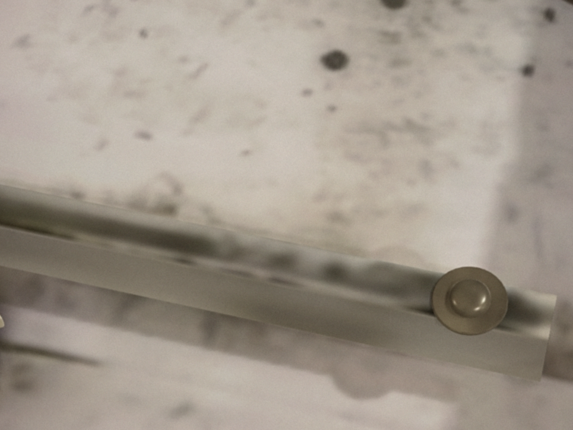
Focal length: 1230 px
Query: Is the surface at (298, 60) or is the surface at (410, 429) the farther one from the camera?
Result: The surface at (298, 60)
Query: Need to know if the grey metal rail at (188, 269) is further from the camera than the surface at (244, 78). (Y/N)
Result: N
Query: Using depth, how far is the grey metal rail at (188, 269) from the surface at (244, 78) in inches?
Result: 3.1 inches
Query: Along the viewing direction, how far away is the surface at (116, 183) in inches?
Result: 13.4 inches
